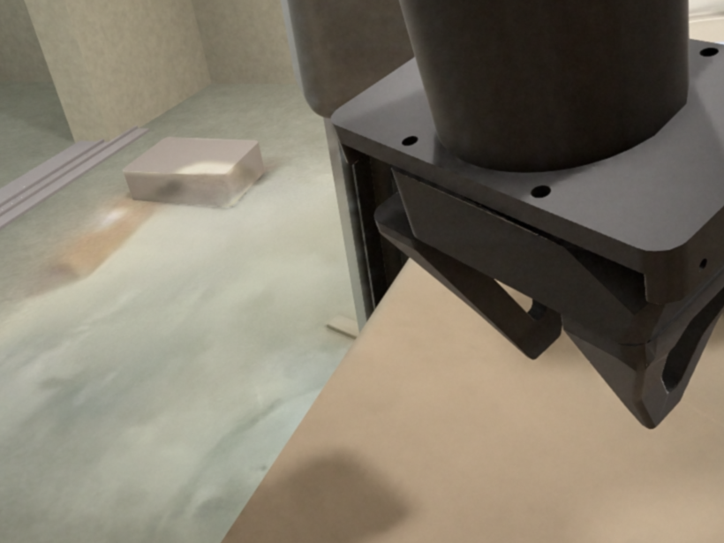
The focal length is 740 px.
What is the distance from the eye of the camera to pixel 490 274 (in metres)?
0.170

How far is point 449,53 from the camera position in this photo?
0.463 ft

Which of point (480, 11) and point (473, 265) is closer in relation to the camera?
point (480, 11)

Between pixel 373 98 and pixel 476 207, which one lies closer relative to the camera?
pixel 476 207

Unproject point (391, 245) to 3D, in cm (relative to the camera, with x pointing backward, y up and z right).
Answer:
(-75.8, 2.6, 3.0)

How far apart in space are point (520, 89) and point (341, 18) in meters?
0.399

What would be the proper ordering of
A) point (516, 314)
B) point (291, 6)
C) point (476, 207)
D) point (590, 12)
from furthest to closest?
point (291, 6) → point (516, 314) → point (476, 207) → point (590, 12)

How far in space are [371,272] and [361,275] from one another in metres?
0.022

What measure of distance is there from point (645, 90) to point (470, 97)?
0.033m

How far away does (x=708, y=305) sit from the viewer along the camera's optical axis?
188mm

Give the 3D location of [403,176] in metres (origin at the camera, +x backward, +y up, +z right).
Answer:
(-0.175, 0.022, 0.010)

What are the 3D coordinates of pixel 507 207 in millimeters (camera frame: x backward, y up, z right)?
(-150, 13, 29)

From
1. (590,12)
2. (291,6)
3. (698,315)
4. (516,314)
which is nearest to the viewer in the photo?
(590,12)

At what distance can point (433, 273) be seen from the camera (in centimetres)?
21.2

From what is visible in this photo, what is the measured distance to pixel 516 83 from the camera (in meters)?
0.137

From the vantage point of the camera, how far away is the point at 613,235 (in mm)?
129

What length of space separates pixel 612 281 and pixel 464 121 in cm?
4.3

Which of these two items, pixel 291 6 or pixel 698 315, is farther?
pixel 291 6

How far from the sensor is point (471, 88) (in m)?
0.143

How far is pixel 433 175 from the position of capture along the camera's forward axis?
165 millimetres

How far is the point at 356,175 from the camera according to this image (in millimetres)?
695

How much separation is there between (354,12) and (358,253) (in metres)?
0.294

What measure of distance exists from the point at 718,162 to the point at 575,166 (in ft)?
0.086
